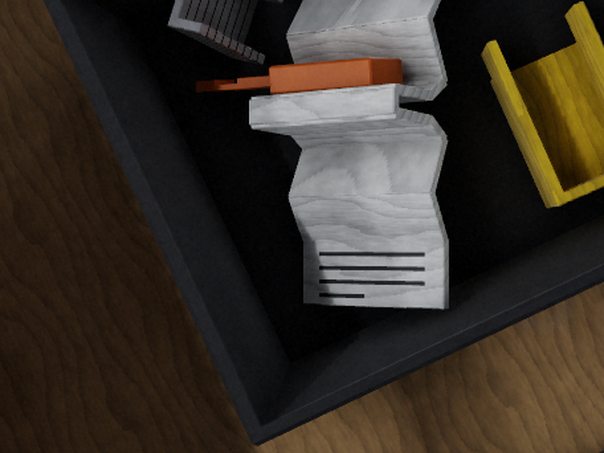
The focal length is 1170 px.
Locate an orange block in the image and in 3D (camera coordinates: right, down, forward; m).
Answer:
(351, 73), at (0.013, -0.041, 0.311)

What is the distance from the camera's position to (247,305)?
33.6 cm

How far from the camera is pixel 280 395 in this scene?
0.321 meters

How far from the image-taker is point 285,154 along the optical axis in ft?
1.151

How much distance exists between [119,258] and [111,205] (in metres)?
0.016

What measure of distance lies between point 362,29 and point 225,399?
0.391 ft

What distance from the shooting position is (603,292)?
1.157 feet

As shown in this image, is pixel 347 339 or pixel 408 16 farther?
pixel 347 339

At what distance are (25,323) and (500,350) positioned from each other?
0.145m

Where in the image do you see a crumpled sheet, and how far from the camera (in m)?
(391,240), 0.329 m

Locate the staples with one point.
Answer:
(227, 19)

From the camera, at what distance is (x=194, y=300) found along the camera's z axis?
0.976ft

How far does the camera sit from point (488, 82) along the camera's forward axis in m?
0.348

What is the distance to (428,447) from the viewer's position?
0.355 meters

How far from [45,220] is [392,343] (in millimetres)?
118

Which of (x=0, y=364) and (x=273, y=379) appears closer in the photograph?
(x=273, y=379)

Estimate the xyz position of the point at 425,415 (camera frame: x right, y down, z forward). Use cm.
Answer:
(3.8, 5.7, 35.5)

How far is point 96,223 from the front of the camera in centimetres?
36.2

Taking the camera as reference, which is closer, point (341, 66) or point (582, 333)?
point (341, 66)

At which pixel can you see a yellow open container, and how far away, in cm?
(599, 147), 34.3 cm

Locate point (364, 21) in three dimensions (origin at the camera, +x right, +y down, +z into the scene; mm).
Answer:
(18, -57, 326)
